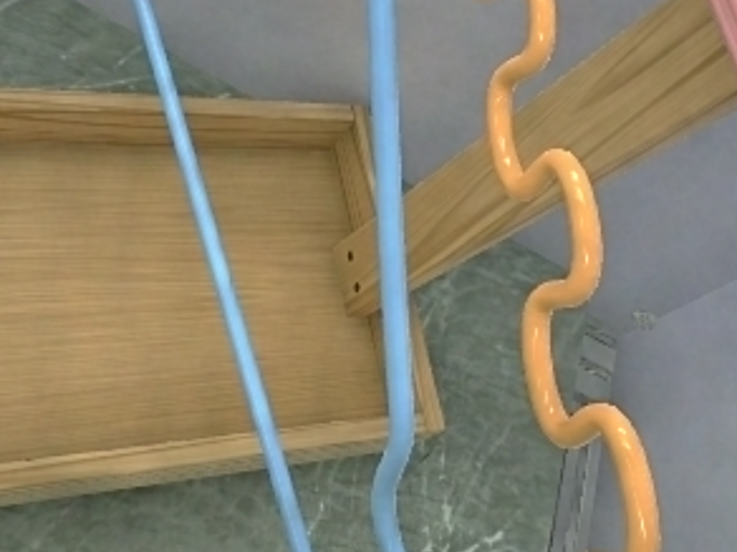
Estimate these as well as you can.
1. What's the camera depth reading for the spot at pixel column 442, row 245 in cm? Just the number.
50.3
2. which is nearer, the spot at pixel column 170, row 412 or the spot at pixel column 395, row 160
spot at pixel column 395, row 160
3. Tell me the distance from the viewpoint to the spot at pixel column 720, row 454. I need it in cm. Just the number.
62.5
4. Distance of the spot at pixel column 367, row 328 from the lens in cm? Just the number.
61.5
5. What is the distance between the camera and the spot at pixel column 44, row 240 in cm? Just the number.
54.0
